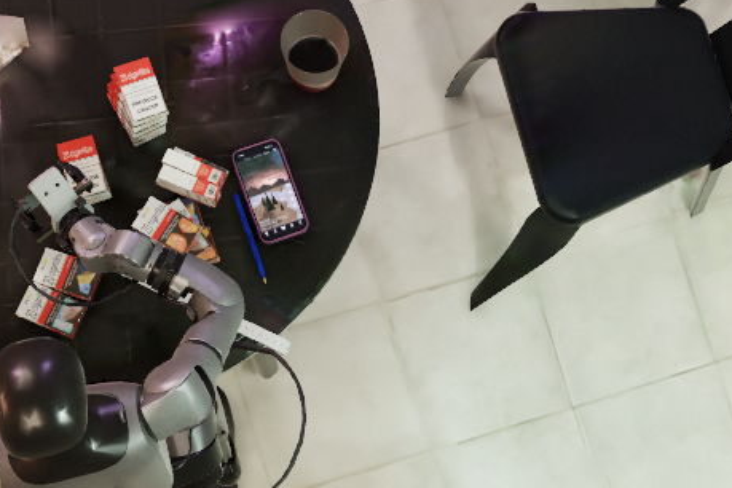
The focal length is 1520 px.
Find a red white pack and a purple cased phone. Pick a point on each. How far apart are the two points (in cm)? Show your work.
Red white pack: pixel (190, 190), depth ≈ 230.4 cm
Purple cased phone: pixel (283, 216), depth ≈ 240.2 cm
Offset across the image ≈ 13.4 cm
Depth offset = 240.2 − 230.4 = 9.8 cm
Straight-line distance = √(offset across the image² + depth offset²) = √(13.4² + 9.8²) = 16.6 cm
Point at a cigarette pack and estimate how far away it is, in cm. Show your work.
Location: (150, 98)
Edge pixels: (130, 62), (151, 119)
Size in pixels = √((151 − 130)² + (119 − 62)²) = 61 px
Actual size ≈ 9.4 cm
Distance from the camera = focal length × actual size ÷ size in pixels = 1520 × 9.4 ÷ 61 = 234.2 cm
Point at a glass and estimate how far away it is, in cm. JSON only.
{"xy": [313, 64], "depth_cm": 243.0}
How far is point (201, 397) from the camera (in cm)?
200.7
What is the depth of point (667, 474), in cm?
313.2
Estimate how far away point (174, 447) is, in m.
2.355
